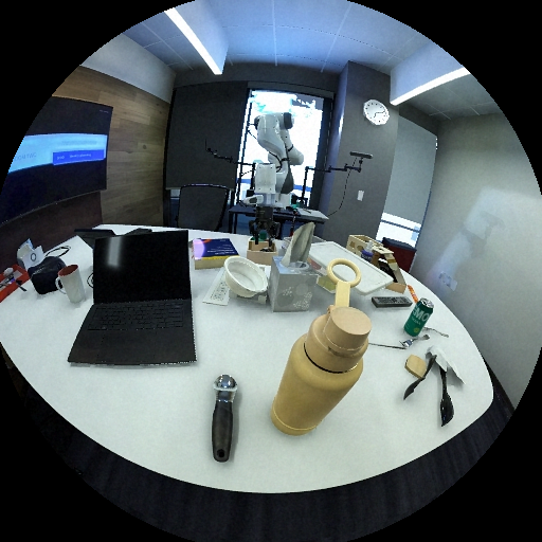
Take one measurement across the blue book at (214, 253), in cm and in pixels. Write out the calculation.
Physical size: about 18.6 cm
Edges: (193, 254), (238, 252)
Size in pixels = sqrt((238 - 193)^2 + (254 - 252)^2) = 45 px
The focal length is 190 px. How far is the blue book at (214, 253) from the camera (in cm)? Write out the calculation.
Depth = focal length * physical size / size in pixels = 190 * 18.6 / 45 = 78.5 cm
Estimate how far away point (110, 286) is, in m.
0.454
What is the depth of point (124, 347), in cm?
33.1
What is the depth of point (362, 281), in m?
0.549
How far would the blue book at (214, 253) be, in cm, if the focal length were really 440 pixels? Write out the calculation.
Depth = focal length * physical size / size in pixels = 440 * 18.6 / 45 = 181.9 cm
